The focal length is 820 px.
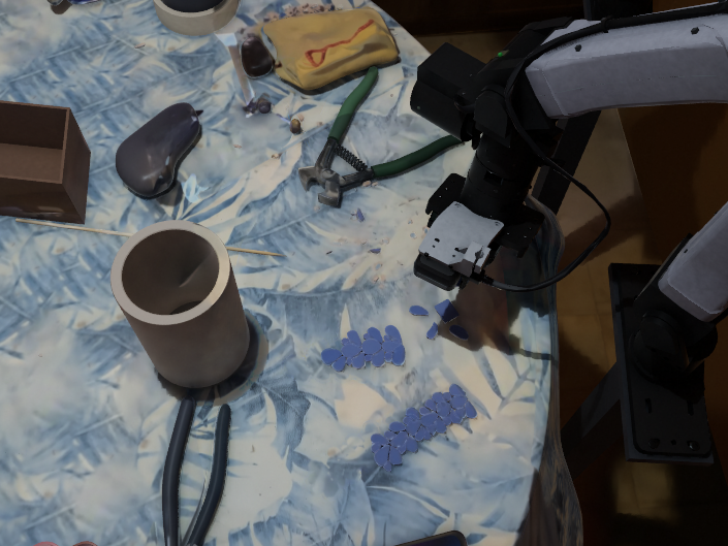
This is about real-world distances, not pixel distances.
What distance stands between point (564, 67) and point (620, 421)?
0.51 meters

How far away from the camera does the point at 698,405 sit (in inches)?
31.06

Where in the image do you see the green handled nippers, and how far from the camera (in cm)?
[316, 171], 91.8 cm

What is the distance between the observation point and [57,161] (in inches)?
36.74

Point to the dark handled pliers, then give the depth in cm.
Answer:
[170, 499], 75.4 cm

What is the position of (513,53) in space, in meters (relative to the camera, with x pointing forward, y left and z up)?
(0.636, -0.116, 0.171)

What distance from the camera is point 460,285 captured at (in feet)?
2.71

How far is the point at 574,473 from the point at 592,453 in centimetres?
10.9

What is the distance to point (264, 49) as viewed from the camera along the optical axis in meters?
1.00

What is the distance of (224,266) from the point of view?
2.305 feet

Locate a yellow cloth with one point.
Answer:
(303, 60)

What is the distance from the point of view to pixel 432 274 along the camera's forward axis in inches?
28.59

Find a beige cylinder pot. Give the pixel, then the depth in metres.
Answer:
(175, 261), 0.770 metres

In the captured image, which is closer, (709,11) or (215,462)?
(709,11)

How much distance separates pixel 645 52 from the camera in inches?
20.89

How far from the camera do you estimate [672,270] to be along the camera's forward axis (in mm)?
669

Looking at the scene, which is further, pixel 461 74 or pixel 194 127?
pixel 194 127

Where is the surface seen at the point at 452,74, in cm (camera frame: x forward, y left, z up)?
(70.7, -7.7, 17.1)

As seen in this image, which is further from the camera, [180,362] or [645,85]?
[180,362]

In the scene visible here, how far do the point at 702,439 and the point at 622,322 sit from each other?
0.14 m

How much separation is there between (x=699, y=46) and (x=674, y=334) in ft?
0.93
